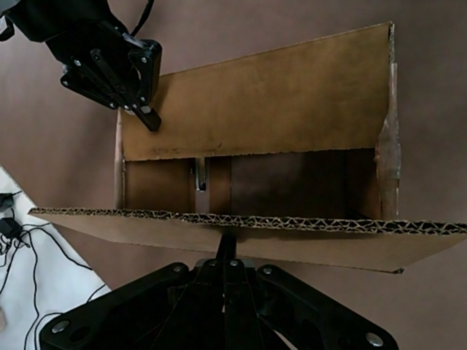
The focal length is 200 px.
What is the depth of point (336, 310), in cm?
7.9
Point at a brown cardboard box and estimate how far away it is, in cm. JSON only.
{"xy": [196, 119], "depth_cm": 25.9}
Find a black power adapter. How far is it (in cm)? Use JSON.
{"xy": [8, 222], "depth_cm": 71.8}
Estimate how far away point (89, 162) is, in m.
0.612
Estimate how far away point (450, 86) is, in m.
0.325
